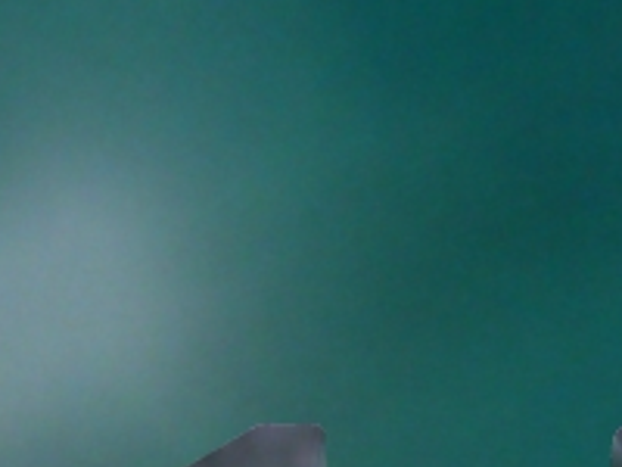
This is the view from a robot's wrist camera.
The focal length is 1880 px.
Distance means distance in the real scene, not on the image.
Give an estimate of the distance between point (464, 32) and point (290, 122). 2.9 cm.
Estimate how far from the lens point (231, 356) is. 27.3 cm.
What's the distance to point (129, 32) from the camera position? 28.9 cm.
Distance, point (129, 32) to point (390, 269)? 5.7 cm.
